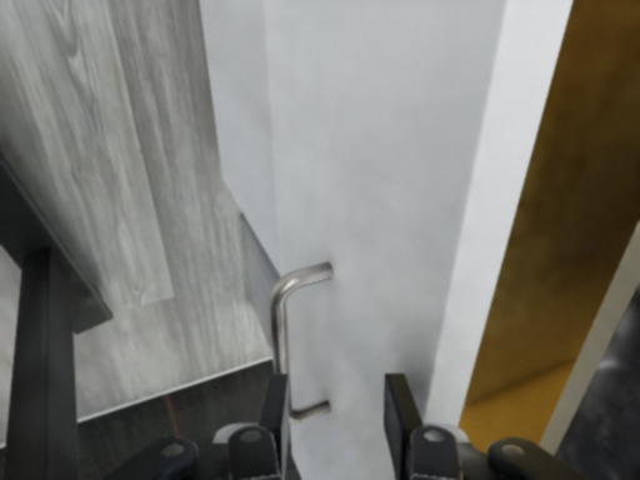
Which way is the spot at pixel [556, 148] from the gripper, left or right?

Right

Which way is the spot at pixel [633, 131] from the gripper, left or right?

Right

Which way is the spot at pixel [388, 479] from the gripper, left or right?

Right

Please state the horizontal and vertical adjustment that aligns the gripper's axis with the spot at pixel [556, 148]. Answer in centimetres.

14cm to the right; 9cm up

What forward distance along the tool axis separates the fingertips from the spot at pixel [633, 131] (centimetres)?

16cm

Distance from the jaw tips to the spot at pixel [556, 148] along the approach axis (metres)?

0.14m

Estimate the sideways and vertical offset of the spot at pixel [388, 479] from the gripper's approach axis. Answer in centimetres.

3cm to the right; 6cm down

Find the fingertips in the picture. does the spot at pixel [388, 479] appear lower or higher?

Lower

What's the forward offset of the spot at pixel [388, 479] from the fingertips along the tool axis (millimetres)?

39mm

